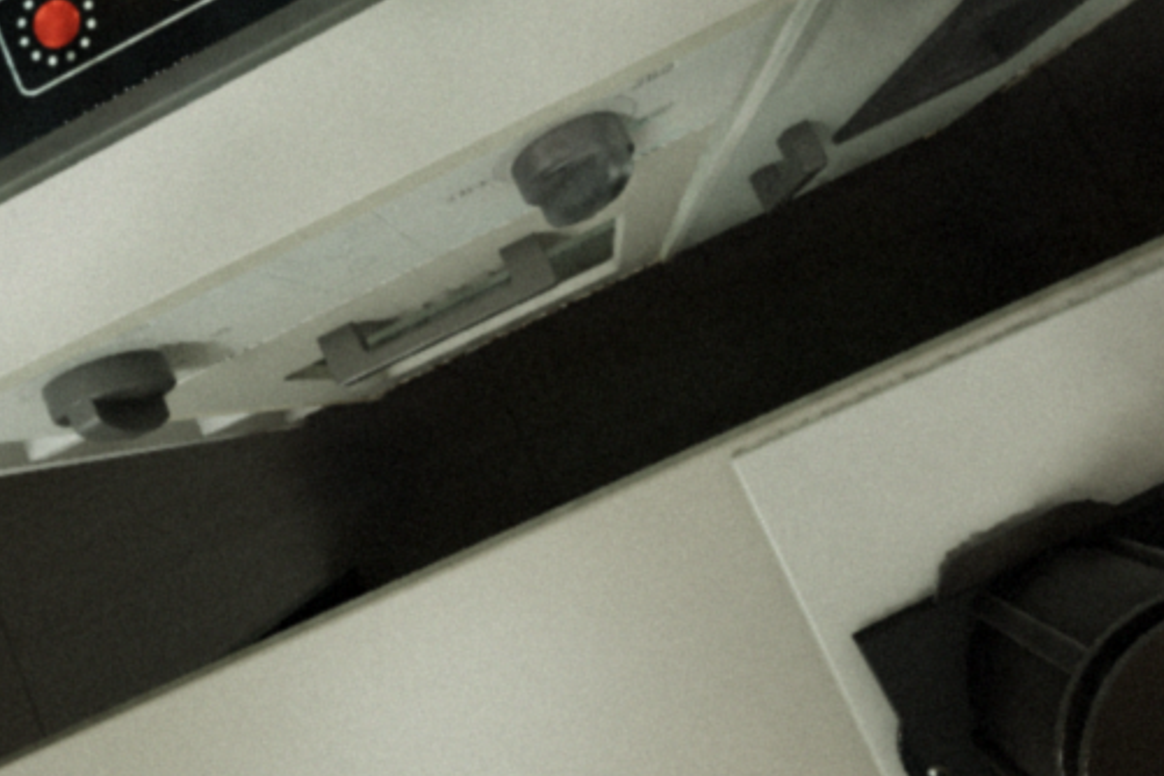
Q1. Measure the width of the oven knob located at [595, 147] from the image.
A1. 3.9 cm

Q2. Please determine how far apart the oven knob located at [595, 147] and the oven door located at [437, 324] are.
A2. 15.0 cm

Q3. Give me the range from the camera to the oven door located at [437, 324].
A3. 34.6 cm

